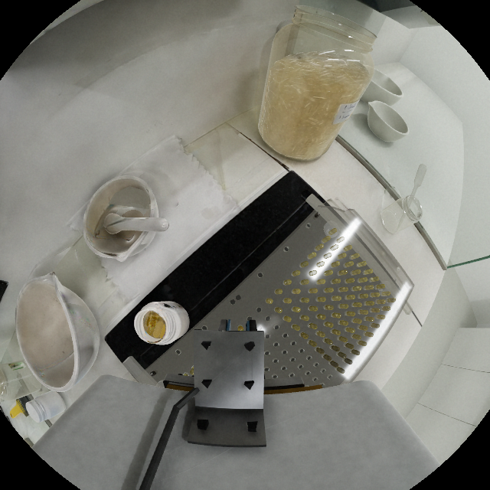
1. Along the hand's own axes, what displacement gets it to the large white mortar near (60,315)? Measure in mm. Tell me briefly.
You'd move 316 millimeters left, 49 millimeters down and 48 millimeters forward.
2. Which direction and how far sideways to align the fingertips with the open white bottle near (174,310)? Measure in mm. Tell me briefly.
73 millimeters left or so.
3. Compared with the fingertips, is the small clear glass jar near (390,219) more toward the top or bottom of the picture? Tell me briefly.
The small clear glass jar near (390,219) is nearer the top of the picture than the fingertips.
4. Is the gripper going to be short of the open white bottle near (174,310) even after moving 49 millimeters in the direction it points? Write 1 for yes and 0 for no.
0
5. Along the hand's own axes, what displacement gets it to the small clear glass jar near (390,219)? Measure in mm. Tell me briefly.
Head 274 millimeters right, 113 millimeters up and 136 millimeters forward.
